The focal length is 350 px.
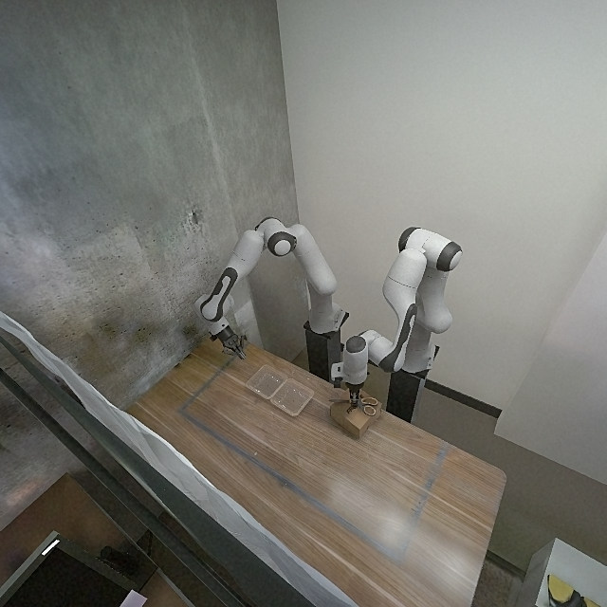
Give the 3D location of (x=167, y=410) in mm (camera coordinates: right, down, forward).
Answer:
(-620, 486, 1589)

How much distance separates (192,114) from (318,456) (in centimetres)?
145.9

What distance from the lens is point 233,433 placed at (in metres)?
1.475

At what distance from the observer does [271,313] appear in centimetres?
236.8

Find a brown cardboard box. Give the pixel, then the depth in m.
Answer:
(354, 419), 1.386 m

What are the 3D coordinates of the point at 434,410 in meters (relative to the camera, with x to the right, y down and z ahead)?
(0.913, 0.742, 2.423)

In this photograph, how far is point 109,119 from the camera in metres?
1.164

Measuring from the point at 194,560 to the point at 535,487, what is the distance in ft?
7.354

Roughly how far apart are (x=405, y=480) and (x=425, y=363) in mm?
518

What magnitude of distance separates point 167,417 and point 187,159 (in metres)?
1.123

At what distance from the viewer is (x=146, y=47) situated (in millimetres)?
1186

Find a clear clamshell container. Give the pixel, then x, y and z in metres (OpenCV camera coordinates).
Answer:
(301, 396), at (-0.011, 0.424, 1.582)

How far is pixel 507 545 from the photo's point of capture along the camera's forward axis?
5.960ft

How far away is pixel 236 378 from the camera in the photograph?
1689 mm

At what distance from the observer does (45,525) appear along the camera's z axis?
1307mm

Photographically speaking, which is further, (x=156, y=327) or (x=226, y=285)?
(x=156, y=327)

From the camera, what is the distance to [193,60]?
4.384 feet

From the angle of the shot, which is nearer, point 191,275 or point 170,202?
point 170,202

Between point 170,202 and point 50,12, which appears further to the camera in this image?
point 170,202
